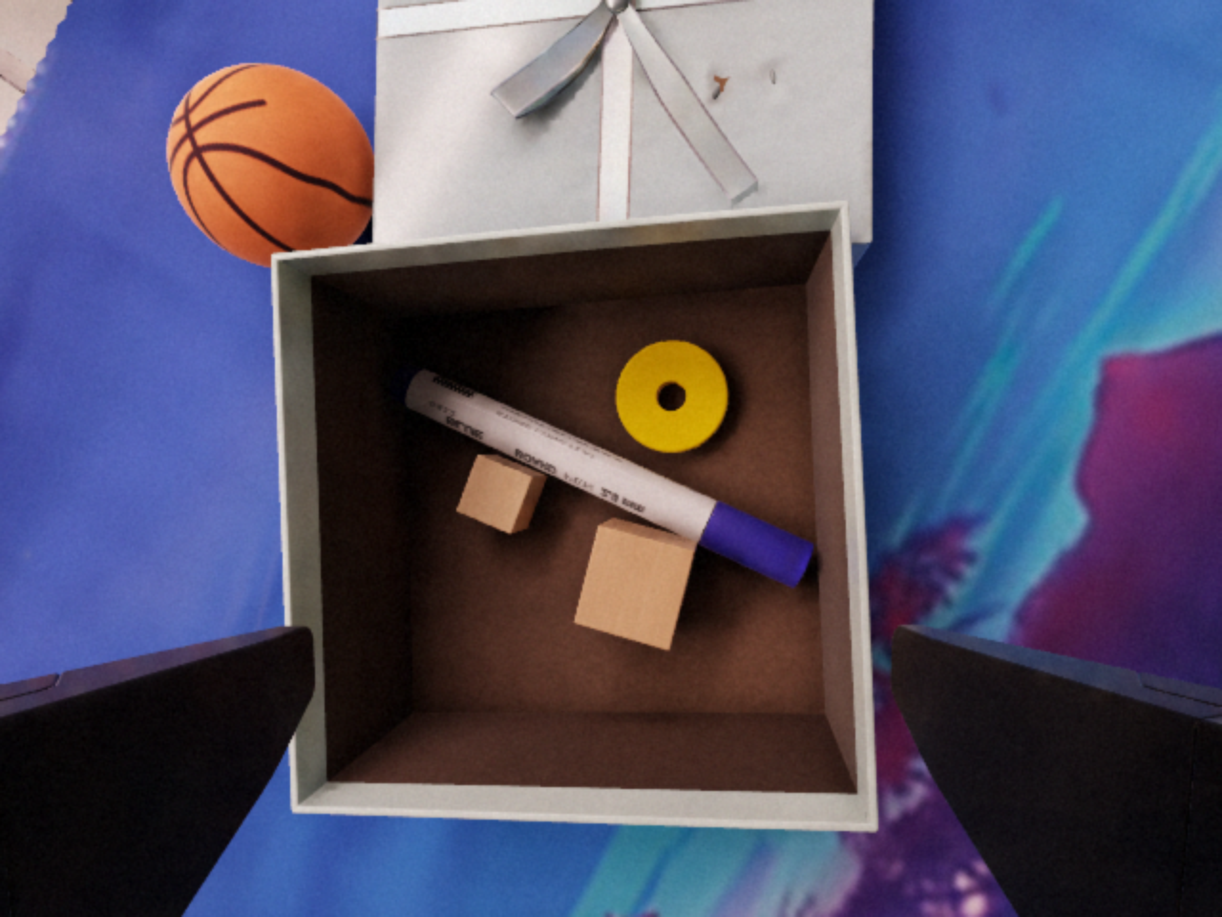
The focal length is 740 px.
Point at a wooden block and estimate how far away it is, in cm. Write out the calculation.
Pixel: (644, 612)
Opposite edges: (621, 635), (650, 527)
Apparent size = sqrt((650 - 621)^2 + (635 - 527)^2) = 112 px
Physical size ≈ 3.5 cm
Depth = focal length * physical size / apparent size = 740 * 3.5 / 112 = 23.1 cm
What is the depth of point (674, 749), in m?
0.214
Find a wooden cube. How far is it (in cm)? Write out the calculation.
Pixel: (505, 484)
Opposite edges: (468, 480), (534, 507)
Apparent size = sqrt((534 - 468)^2 + (507 - 480)^2) = 71 px
Physical size ≈ 2.4 cm
Depth = focal length * physical size / apparent size = 740 * 2.4 / 71 = 25.0 cm
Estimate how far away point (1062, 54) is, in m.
0.229
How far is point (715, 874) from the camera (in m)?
0.243
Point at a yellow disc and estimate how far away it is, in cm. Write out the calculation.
Pixel: (640, 375)
Opposite edges: (672, 340), (672, 452)
Apparent size = 452 - 340 = 112 px
Physical size ≈ 3.6 cm
Depth = focal length * physical size / apparent size = 740 * 3.6 / 112 = 23.8 cm
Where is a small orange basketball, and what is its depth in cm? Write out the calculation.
Pixel: (262, 167)
Opposite edges: (173, 186), (366, 136)
Apparent size = sqrt((366 - 173)^2 + (186 - 136)^2) = 199 px
Physical size ≈ 5.7 cm
Depth = focal length * physical size / apparent size = 740 * 5.7 / 199 = 21.2 cm
